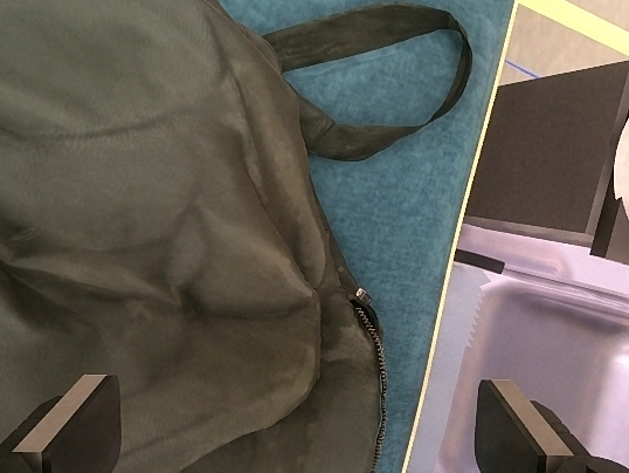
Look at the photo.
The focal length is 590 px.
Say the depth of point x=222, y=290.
Depth: 309 millimeters.
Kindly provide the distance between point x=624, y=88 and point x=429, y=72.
Around 174 millimeters.
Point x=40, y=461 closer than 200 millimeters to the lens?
yes
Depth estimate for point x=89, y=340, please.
Roughly 297 millimeters.
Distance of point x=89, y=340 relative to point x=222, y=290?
69 millimeters or so.
